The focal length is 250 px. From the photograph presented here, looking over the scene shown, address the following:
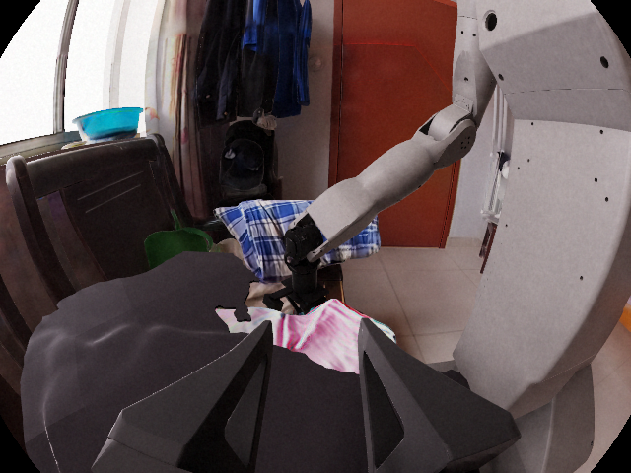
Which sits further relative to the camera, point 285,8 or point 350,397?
point 285,8

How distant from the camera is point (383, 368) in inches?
2.60

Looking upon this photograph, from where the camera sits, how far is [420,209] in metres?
1.795

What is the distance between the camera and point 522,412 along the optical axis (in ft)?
0.683

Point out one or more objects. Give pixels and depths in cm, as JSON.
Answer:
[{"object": "blue basin", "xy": [99, 131], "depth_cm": 62.0}]

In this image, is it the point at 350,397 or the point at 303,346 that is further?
the point at 303,346

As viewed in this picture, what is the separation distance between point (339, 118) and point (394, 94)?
435mm

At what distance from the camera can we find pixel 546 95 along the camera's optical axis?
145 mm

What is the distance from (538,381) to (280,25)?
1.650m

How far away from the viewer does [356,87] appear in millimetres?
1456

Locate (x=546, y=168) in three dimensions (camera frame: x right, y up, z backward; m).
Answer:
(0.250, 0.073, -0.181)

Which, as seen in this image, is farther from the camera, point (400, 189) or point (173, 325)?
point (400, 189)

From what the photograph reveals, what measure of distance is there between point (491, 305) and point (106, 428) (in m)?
0.442

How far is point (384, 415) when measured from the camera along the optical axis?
7.4cm

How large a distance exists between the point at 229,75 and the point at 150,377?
46.43 inches

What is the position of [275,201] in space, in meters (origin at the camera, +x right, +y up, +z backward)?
(-0.140, 0.123, -0.863)

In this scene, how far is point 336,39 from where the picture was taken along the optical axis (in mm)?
1315

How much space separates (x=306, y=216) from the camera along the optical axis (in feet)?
1.701
